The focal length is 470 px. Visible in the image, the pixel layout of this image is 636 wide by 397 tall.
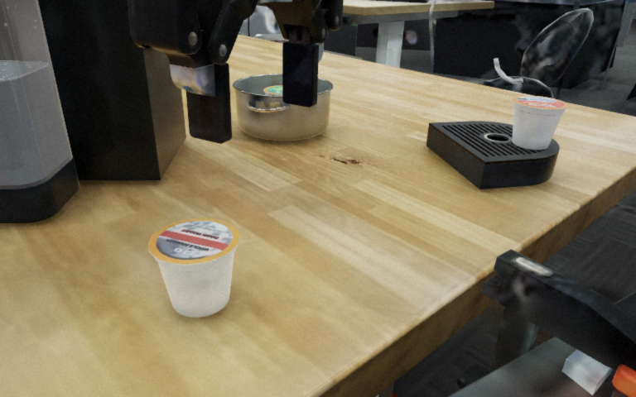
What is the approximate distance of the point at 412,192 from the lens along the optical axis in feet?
1.435

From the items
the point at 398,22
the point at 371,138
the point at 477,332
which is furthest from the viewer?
the point at 398,22

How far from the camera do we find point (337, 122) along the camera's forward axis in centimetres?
62.5

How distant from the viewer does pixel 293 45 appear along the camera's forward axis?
0.286 m

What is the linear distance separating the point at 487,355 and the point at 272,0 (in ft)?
4.085

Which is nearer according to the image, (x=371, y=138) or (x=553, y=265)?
(x=371, y=138)

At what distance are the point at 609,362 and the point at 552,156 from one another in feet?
0.924

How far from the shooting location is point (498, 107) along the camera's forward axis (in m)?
0.718

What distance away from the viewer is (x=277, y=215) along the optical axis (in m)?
0.390

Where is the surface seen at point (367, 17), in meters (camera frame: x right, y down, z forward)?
(0.155, -0.569, 1.480)

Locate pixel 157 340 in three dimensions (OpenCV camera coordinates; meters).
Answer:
(-0.088, 0.078, 0.258)

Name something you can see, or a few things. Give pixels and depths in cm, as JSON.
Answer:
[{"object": "white coffee pod", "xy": [535, 115], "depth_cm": 44.3}, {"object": "drip tray", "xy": [469, 149], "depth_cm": 45.9}]

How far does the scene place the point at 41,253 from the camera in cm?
33.1

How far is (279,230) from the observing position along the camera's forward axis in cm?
36.8

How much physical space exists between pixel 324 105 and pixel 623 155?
350mm

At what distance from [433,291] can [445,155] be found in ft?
0.768

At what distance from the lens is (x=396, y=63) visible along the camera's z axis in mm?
1639

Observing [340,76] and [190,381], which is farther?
[340,76]
